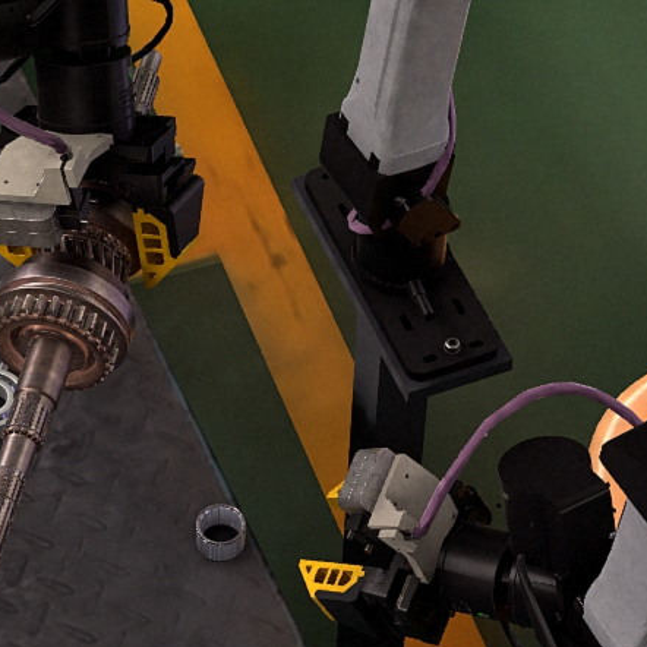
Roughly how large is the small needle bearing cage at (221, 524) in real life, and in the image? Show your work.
Actual span ~ 3.8 cm
Edges: (221, 503), (221, 561)
Apparent span = 561 - 503 = 58 px
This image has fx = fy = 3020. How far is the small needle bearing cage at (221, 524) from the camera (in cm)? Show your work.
Depth = focal length * actual span / apparent span = 3020 * 3.8 / 58 = 197.9 cm
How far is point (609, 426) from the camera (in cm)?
240.9
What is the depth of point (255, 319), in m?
2.976
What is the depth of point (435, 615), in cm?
190.7
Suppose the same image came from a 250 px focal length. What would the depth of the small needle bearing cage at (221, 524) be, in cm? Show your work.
Depth = focal length * actual span / apparent span = 250 * 3.8 / 58 = 16.4 cm
